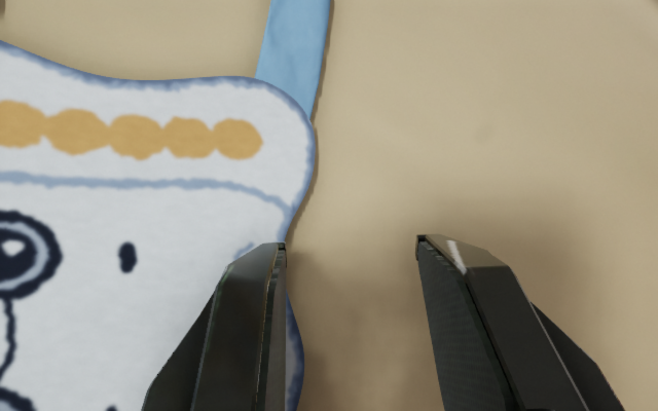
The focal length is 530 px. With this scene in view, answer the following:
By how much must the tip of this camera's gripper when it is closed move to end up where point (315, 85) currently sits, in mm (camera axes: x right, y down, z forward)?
(-8, -38, 18)

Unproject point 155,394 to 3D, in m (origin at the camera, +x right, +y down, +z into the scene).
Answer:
(-0.022, 0.024, 0.068)

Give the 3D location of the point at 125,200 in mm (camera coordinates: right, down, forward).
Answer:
(-40, -1, 104)

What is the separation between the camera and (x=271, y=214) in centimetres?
11.7

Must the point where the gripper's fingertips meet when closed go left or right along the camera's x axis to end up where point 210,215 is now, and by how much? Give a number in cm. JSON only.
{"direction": "left", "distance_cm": 3.0}

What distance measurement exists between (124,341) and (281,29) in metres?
0.078

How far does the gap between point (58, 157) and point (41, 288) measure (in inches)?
0.96

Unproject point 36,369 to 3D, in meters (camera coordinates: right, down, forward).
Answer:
(-0.051, 0.029, 0.093)

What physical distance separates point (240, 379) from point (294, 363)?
5.5cm

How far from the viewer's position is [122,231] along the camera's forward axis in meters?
0.103

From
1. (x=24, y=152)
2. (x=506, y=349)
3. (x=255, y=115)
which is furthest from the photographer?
(x=255, y=115)

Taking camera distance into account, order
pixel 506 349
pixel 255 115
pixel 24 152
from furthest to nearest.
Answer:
pixel 255 115 > pixel 24 152 > pixel 506 349

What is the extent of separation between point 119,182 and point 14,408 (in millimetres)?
43

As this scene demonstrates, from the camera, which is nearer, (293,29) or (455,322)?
(455,322)

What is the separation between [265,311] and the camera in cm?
7.3

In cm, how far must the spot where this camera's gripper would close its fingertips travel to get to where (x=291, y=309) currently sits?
2.0

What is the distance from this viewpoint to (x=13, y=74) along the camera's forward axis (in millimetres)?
99

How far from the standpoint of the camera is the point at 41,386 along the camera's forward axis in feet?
0.306

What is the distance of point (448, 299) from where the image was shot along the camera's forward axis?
82 millimetres

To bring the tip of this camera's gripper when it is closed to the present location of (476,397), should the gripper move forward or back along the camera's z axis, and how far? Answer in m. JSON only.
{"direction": "back", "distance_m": 0.040}

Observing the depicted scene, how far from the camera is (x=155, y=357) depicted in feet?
0.334

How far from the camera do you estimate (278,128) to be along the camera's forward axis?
12.2 cm

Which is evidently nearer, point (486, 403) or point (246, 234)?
point (486, 403)

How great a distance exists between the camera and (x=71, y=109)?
0.336ft

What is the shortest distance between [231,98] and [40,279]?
0.053 m

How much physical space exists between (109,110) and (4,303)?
0.040 m

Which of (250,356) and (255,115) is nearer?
(250,356)
